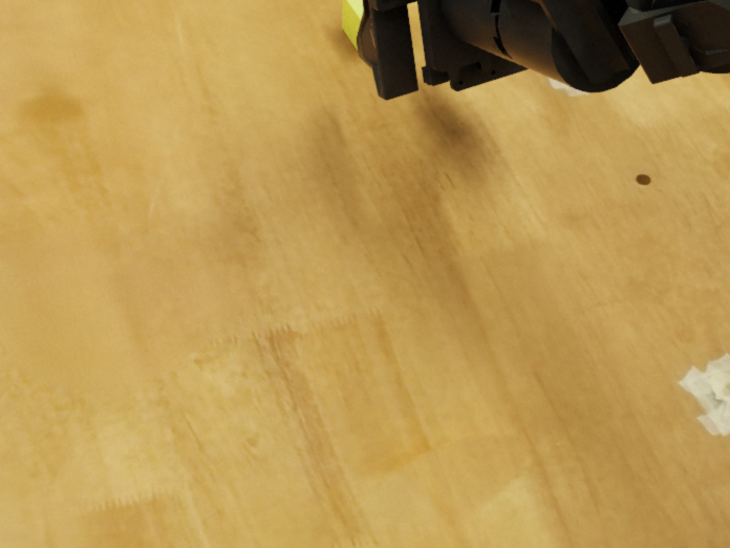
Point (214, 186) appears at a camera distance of 34.5in.
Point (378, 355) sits 31.7in from the camera.
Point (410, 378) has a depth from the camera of 31.4in.
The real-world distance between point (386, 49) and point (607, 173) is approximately 6.5in.
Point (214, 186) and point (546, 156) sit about 7.7in from each other.
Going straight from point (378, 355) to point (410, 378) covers 0.9in.
